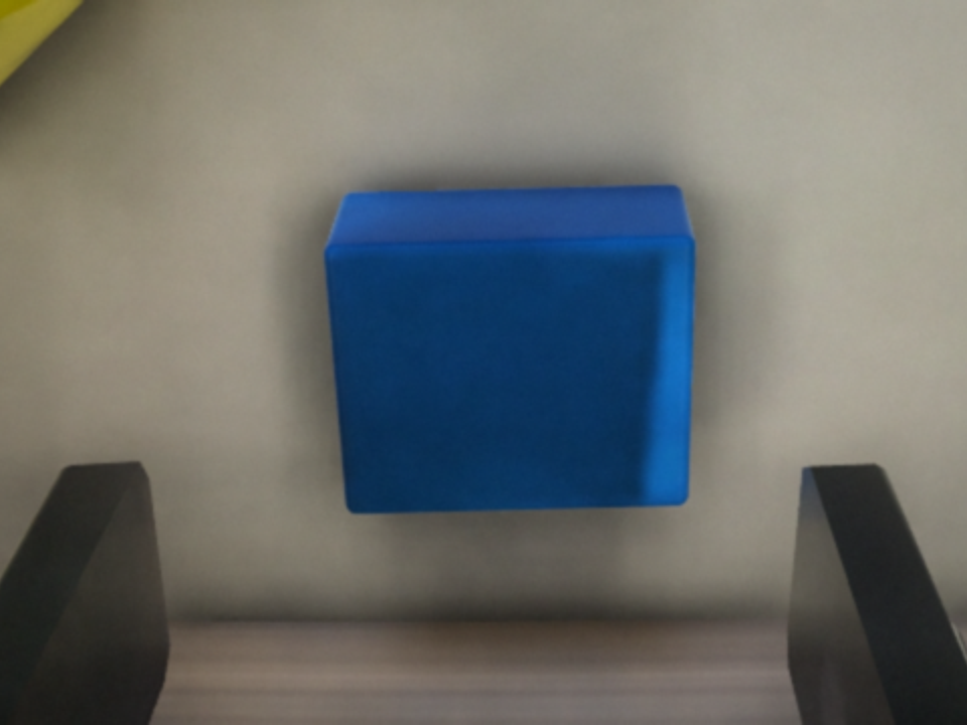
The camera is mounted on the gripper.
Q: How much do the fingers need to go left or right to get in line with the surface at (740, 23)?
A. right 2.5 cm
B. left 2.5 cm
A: A
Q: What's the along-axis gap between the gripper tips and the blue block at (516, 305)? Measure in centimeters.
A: 1.6 cm
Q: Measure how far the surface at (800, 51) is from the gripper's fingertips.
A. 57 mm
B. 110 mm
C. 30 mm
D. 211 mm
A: A
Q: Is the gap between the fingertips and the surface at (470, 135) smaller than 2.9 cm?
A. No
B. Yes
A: A
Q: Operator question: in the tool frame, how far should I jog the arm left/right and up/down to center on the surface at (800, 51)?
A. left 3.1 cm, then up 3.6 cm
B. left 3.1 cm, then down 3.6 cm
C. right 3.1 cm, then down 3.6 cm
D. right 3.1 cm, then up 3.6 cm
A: D
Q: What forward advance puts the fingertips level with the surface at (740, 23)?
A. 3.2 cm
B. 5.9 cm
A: A
